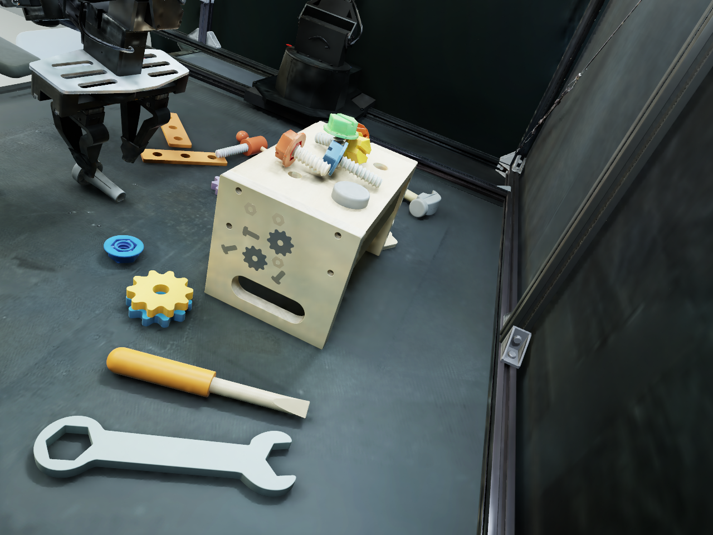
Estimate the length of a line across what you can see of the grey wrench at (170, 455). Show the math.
Physical size ≈ 14.3 cm
Edges: (33, 445), (267, 463)
Size in pixels = √((267 − 33)² + (463 − 445)²) = 235 px
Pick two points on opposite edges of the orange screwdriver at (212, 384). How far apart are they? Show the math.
Physical size ≈ 15.2 cm
Edges: (107, 357), (307, 409)
Size in pixels = √((307 − 107)² + (409 − 357)²) = 207 px
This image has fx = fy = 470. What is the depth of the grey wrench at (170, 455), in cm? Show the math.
Distance from the camera = focal length × physical size ÷ size in pixels = 470 × 14.3 ÷ 235 = 28.6 cm
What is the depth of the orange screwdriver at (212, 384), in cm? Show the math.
Distance from the camera = focal length × physical size ÷ size in pixels = 470 × 15.2 ÷ 207 = 34.5 cm
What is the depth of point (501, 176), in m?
0.973
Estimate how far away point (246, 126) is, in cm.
79.6
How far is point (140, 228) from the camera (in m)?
0.498
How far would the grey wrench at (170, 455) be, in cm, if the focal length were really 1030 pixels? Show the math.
Distance from the camera = focal length × physical size ÷ size in pixels = 1030 × 14.3 ÷ 235 = 62.7 cm
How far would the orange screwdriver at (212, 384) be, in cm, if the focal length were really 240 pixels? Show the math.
Distance from the camera = focal length × physical size ÷ size in pixels = 240 × 15.2 ÷ 207 = 17.6 cm
